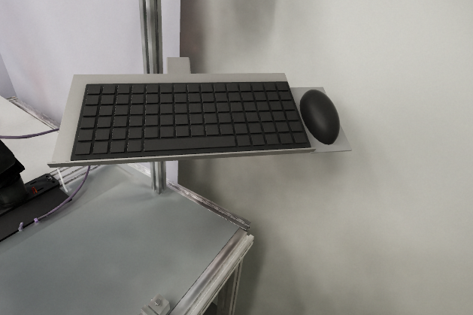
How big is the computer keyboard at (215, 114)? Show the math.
Real size ~ 34.7 cm
Opposite edges: (78, 122), (297, 110)
Size in the image = sqrt((297 - 78)**2 + (122 - 110)**2) = 219 px
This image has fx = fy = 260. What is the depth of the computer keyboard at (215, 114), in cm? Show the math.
Distance from the camera = focal length * real size / size in the image = 260 * 34.7 / 219 = 41.2 cm
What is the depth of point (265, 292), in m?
0.939
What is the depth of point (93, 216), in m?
0.644
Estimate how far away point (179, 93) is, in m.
0.444
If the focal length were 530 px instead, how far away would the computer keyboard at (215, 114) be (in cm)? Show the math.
Distance from the camera = focal length * real size / size in the image = 530 * 34.7 / 219 = 84.0 cm
